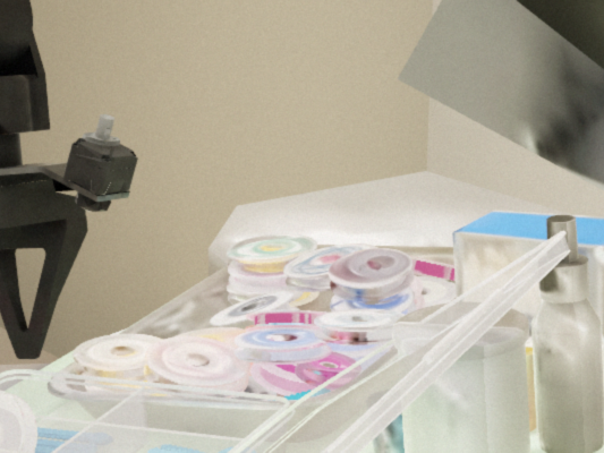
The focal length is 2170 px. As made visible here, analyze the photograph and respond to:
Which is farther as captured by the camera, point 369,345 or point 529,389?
point 369,345

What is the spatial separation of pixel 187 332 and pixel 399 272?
132 mm

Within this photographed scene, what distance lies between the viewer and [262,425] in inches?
43.47

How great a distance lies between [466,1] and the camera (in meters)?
1.778

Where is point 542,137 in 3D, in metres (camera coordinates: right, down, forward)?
(0.195, -0.072, 1.766)

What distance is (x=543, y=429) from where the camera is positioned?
1128 millimetres

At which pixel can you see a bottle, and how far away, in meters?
(581,403), 1.116 meters

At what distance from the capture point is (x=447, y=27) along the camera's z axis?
182.1 cm

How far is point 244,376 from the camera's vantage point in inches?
47.68

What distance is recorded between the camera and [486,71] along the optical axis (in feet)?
5.893

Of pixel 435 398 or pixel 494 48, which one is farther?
pixel 494 48

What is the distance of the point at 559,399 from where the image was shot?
1116 millimetres

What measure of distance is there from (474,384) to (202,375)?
19.7cm

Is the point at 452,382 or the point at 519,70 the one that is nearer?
the point at 452,382

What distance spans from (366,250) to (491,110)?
519 millimetres

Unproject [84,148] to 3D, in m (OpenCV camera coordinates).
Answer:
(-0.107, -0.038, 1.066)

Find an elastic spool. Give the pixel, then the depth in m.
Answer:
(335, 330), 1.213 m

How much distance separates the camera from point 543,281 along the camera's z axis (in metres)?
1.108

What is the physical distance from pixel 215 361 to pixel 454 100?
686 mm
